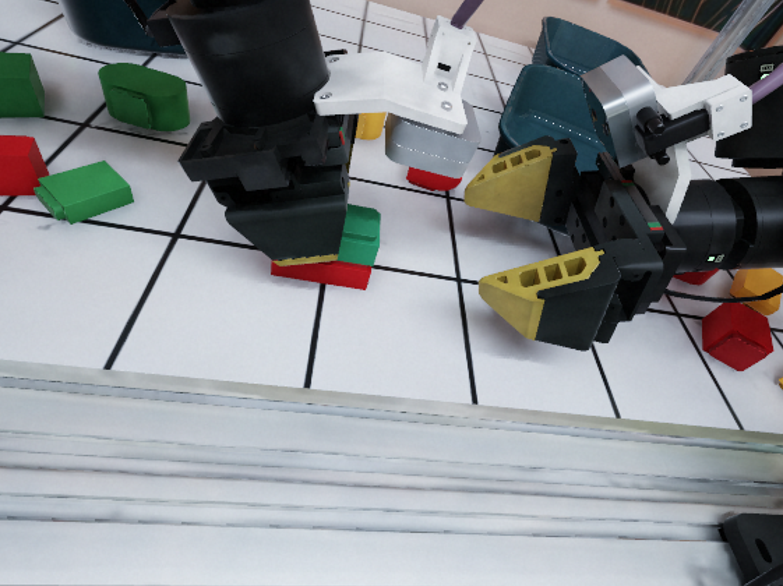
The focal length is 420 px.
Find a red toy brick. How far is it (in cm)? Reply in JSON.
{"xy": [751, 339], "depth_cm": 31.7}
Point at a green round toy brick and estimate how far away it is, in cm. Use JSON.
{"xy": [159, 108], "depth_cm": 33.5}
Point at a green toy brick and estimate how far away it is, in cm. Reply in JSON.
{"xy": [80, 204], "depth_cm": 26.3}
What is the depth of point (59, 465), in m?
0.200
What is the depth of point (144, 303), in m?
0.244
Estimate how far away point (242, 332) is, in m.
0.248
